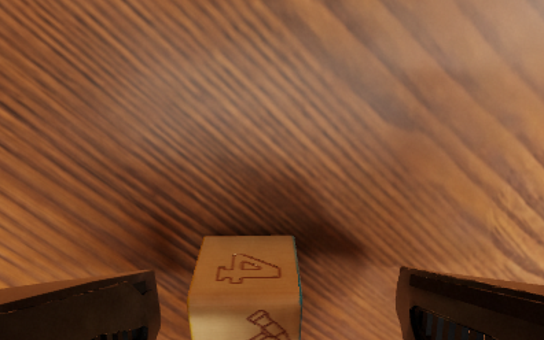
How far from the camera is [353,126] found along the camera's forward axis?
10.0 cm

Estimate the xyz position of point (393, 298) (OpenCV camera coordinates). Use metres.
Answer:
(0.046, 0.049, 0.128)

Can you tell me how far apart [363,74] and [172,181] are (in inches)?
2.54

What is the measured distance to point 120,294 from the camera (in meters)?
0.079

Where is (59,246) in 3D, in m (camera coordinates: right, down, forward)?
(-0.072, 0.026, 0.115)

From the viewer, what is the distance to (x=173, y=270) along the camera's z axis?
12.1 centimetres

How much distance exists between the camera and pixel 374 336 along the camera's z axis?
13.7 centimetres

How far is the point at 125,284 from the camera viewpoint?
0.267 feet

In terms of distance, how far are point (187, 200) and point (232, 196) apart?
0.015 meters

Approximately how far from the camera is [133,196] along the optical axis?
108 mm

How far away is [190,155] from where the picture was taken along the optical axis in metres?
0.103

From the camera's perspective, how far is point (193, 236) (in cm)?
11.5

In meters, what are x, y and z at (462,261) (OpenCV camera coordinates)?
(0.068, 0.033, 0.122)

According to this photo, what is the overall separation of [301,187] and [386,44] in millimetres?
47

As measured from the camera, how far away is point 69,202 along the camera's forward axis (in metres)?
0.109

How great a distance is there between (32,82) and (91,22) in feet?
0.080
